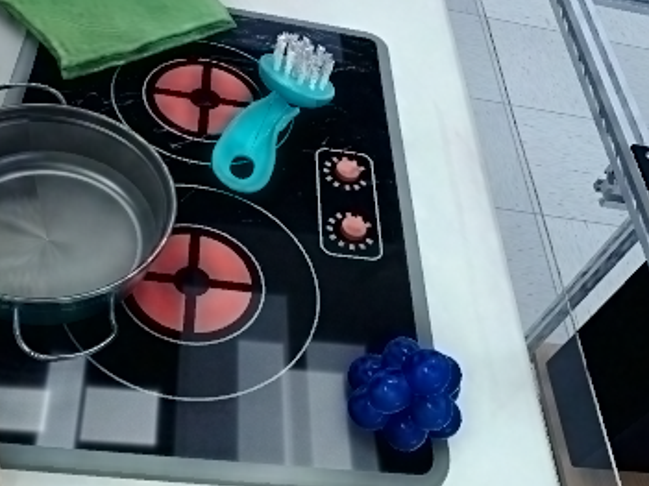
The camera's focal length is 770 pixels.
Any idea how far the blue grapes at (415, 379) is from pixel (239, 85)? In cm, please. 19.4 cm
In this image, which is closer: pixel (130, 307) or the turquoise brush at (300, 65)? pixel (130, 307)
How far do you reckon the silver metal pot at (43, 211) is from pixel (564, 98)? In cm, please. 155.7 cm
What's the distance to the silver metal pot at (43, 211) from the camera position? In cm, please. 31.5 cm
Are the camera and pixel (239, 85) separated by more than 20 cm? yep
How far into the scene is the blue grapes at (415, 379), counting from the camera? In cm, please. 27.8 cm
Answer this for the image: pixel (564, 98) closer to the camera than pixel (563, 10)? nope
Work out how far pixel (592, 348) is from pixel (130, 307). In cm, please. 83.0 cm
